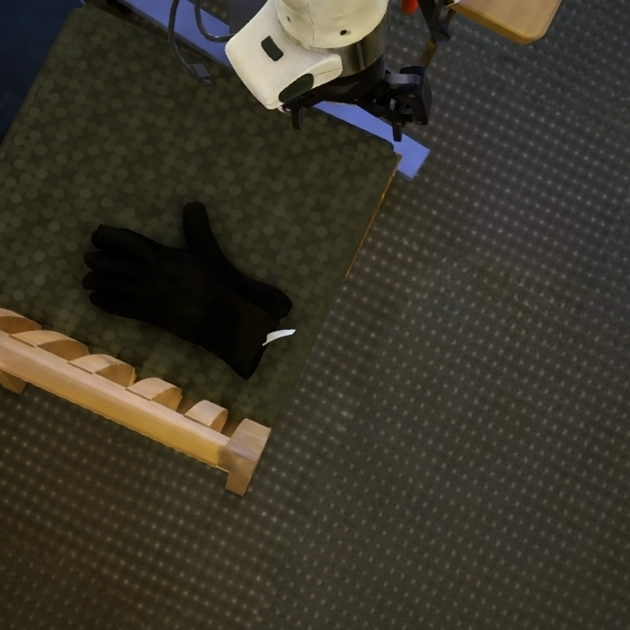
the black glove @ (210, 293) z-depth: 157 cm
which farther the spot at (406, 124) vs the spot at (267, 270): the spot at (267, 270)
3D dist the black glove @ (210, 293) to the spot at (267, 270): 11 cm
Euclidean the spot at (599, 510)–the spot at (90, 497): 89 cm
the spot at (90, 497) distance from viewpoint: 228 cm
